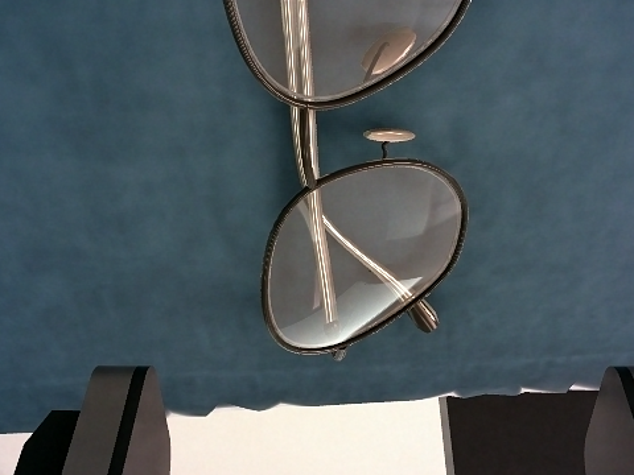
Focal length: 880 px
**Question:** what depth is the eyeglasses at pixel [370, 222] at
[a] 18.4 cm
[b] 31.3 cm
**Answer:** a

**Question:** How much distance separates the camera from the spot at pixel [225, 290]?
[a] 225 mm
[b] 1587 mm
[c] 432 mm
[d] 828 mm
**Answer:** a

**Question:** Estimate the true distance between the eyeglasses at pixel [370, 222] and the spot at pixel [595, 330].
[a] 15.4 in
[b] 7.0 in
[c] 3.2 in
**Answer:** c

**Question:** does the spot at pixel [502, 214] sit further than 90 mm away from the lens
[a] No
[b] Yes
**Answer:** b

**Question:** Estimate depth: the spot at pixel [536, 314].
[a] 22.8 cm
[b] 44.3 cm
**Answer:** a

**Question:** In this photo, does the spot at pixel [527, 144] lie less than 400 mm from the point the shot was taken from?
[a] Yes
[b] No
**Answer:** a

